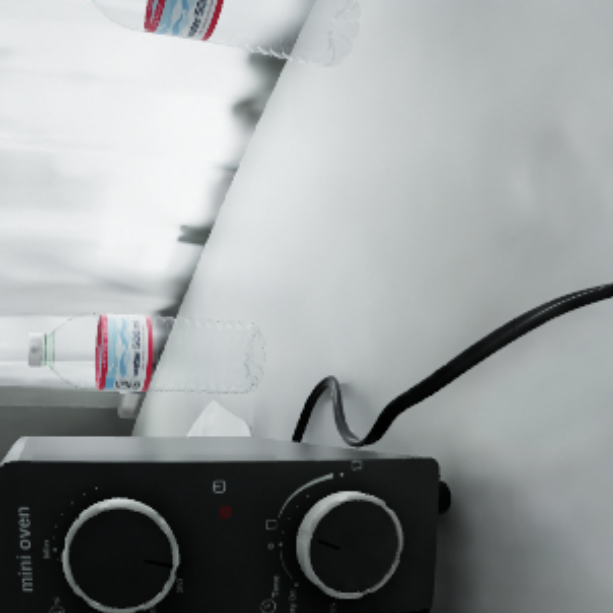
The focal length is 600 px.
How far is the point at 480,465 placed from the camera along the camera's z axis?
0.839 feet

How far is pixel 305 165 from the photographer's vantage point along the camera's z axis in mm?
457

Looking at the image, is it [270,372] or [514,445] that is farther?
[270,372]

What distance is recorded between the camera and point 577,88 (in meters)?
0.219

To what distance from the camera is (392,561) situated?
8.60 inches

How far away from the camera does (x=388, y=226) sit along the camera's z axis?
344 millimetres

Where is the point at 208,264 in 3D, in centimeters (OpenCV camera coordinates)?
(-11.3, -4.9, 68.9)

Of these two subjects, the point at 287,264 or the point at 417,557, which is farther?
the point at 287,264

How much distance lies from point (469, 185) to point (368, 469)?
0.468ft

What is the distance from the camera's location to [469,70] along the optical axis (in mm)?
282

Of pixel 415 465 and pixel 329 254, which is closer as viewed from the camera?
pixel 415 465

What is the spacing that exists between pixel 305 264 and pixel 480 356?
254mm

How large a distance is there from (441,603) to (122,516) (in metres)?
0.168

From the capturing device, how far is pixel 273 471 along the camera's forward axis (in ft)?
0.741

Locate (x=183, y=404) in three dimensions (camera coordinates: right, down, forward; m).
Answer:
(-0.159, 0.126, 0.755)

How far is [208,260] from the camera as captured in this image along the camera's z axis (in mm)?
691

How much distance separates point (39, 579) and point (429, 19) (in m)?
0.340
